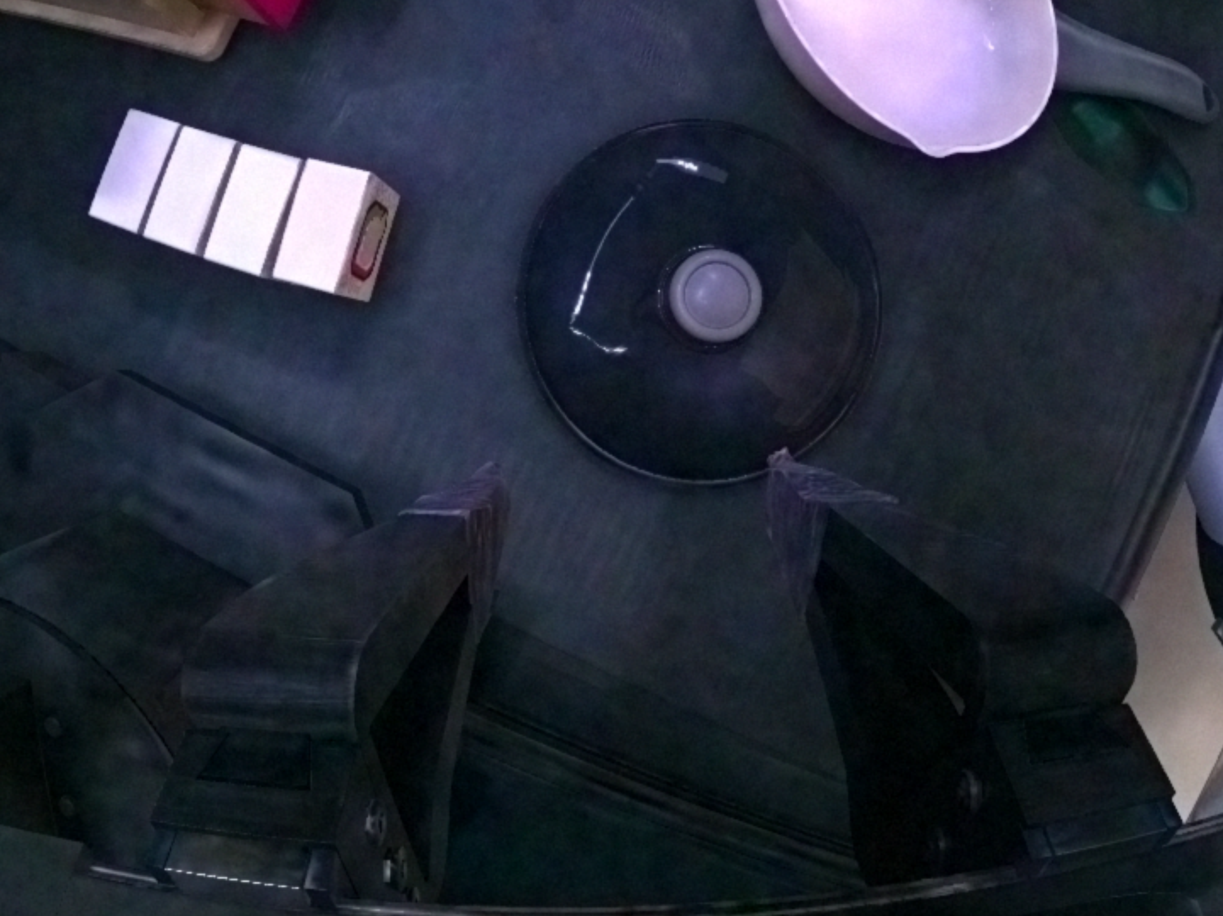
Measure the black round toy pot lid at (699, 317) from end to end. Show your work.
Actual span ≈ 11.8 cm
Endpoints: (699, 119), (699, 489)
Span in the image = 489 - 119 = 370 px
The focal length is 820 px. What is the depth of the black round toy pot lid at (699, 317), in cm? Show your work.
Distance from the camera = focal length * actual span / span in the image = 820 * 11.8 / 370 = 26.2 cm
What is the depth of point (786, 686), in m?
0.27
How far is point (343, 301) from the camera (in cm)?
25.6
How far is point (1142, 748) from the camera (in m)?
0.07
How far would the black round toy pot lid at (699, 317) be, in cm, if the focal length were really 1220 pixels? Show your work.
Distance from the camera = focal length * actual span / span in the image = 1220 * 11.8 / 370 = 38.9 cm
